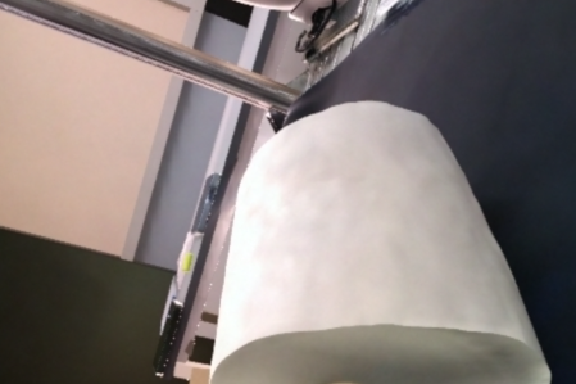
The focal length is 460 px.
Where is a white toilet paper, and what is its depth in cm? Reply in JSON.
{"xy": [373, 200], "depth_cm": 13.5}
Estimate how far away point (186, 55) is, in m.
0.540
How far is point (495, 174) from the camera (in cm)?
19.4
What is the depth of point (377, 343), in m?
0.111
